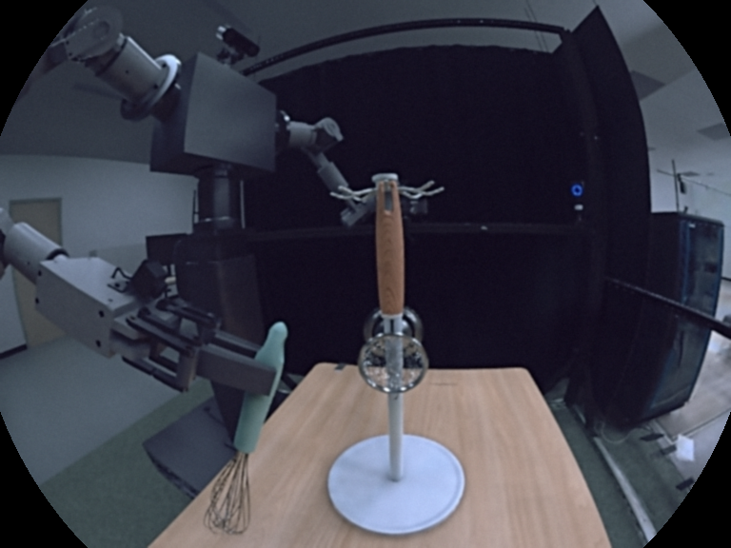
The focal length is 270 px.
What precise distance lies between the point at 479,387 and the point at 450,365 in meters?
1.074

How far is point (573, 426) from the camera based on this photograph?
0.992m

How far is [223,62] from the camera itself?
0.517 m

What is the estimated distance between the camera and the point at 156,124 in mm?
437

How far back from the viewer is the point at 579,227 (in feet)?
3.393

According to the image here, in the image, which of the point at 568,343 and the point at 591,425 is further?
the point at 568,343

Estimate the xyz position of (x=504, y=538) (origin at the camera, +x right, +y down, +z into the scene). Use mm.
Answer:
(178, 338, 188)

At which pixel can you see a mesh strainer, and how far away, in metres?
[393, 298], 0.234 metres

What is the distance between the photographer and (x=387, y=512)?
263 millimetres

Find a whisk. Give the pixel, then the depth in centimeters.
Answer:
[247, 432], 18.7 centimeters

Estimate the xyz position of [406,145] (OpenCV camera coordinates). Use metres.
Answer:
(0.228, -0.710, 1.355)

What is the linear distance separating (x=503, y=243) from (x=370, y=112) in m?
1.074

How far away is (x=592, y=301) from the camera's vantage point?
101.4 centimetres

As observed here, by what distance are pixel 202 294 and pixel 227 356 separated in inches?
19.58

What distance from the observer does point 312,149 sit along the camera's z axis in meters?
0.953

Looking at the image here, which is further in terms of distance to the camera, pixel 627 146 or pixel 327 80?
pixel 327 80

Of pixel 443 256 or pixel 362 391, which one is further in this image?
pixel 443 256

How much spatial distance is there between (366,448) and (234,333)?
0.399 meters

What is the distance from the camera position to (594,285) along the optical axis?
999 millimetres
